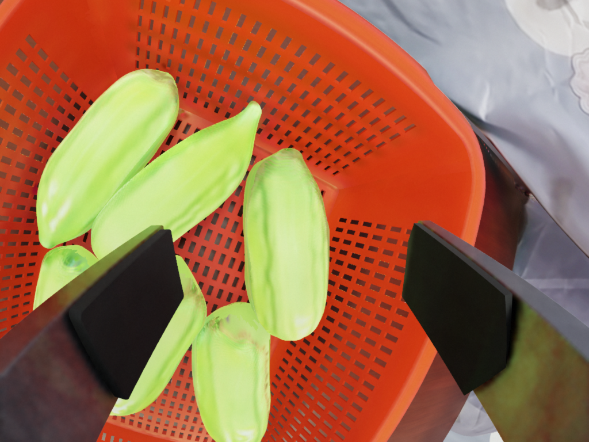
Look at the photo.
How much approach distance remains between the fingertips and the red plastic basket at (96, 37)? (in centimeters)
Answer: Around 5.6cm.
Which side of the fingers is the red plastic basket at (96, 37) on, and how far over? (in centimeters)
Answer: Left: 10.8cm.
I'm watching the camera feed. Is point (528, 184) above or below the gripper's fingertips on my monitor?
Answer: Above.
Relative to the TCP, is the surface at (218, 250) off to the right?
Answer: Nope.
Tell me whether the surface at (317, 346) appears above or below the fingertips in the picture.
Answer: Below.
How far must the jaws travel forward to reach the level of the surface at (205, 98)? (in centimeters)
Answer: Around 9.5cm.
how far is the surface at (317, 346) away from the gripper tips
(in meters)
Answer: Around 0.113m.
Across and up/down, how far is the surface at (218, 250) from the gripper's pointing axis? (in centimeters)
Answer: Left: 4.7cm / down: 3.7cm.
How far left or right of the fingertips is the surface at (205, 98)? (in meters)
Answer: Left: 0.051m.
